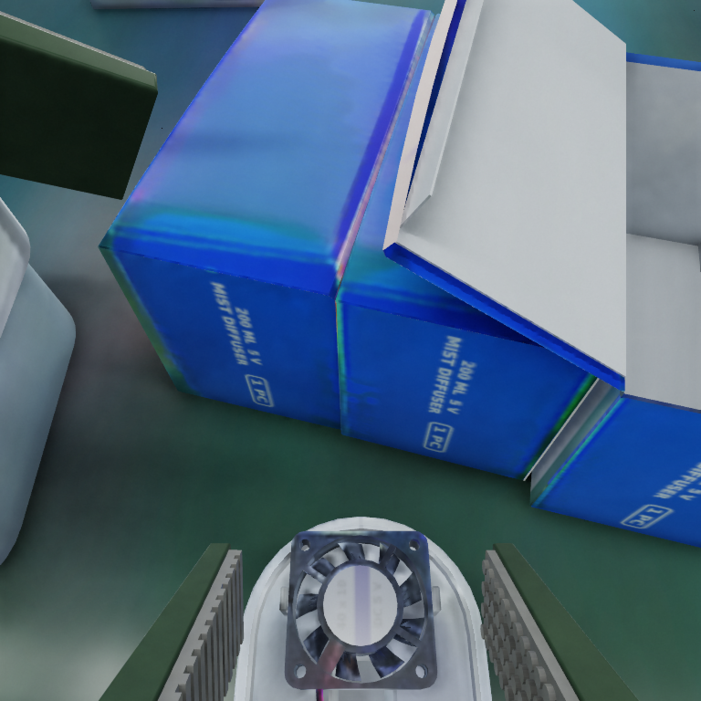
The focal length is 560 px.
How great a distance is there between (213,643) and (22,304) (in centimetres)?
19.8

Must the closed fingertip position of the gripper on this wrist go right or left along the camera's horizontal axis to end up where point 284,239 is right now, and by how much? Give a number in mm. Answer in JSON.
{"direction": "left", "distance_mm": 25}

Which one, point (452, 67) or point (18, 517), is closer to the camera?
point (452, 67)

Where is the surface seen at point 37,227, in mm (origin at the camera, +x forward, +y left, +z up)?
(330, 184, 72)

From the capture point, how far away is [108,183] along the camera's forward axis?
0.322ft

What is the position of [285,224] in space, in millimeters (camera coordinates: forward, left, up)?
(190, 22, 43)

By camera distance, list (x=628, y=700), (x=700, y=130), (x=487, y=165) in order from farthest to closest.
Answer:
(x=700, y=130) → (x=487, y=165) → (x=628, y=700)

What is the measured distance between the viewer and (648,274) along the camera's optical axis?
1.004ft

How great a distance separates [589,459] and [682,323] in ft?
0.47

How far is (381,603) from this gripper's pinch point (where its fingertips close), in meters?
0.02

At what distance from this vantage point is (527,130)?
6.99 inches

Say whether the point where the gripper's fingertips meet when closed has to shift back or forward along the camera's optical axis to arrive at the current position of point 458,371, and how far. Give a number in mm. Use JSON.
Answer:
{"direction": "forward", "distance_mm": 54}

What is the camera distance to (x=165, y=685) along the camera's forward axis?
0.09m

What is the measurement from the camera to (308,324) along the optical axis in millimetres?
191

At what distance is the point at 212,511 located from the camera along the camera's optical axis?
24.0cm

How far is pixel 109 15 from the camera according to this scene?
0.46 metres

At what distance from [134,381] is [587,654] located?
23.6 cm

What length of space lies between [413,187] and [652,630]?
193 mm

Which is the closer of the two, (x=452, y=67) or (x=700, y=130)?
(x=452, y=67)

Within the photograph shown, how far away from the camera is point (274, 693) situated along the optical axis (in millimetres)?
147

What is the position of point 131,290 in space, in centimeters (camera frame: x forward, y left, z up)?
(20.3, 7.9, 2.2)

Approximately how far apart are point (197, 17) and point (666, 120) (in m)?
0.37

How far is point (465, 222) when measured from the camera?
14.6cm

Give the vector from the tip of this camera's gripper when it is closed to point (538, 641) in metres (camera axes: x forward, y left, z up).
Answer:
(-0.038, -0.029, 0.007)

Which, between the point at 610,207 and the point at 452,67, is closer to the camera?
the point at 452,67

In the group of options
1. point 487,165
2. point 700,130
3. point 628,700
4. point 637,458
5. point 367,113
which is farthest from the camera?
point 700,130

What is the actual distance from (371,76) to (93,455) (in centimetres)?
20.6
